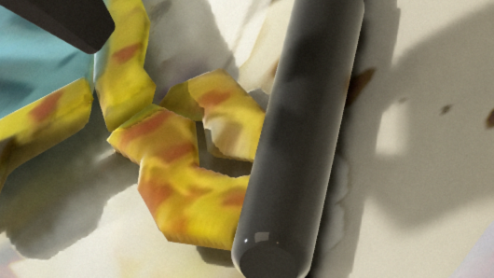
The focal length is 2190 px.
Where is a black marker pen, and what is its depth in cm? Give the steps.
Location: (307, 93)
Opposite edges: (268, 101), (341, 117)
Size in the image = √((341 − 268)² + (117 − 101)²) = 75 px
True size ≈ 1.9 cm
Depth = focal length × true size / size in the image = 2190 × 1.9 / 75 = 55.5 cm
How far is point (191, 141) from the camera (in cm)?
57.6
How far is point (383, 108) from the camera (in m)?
0.548
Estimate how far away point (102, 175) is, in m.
0.644
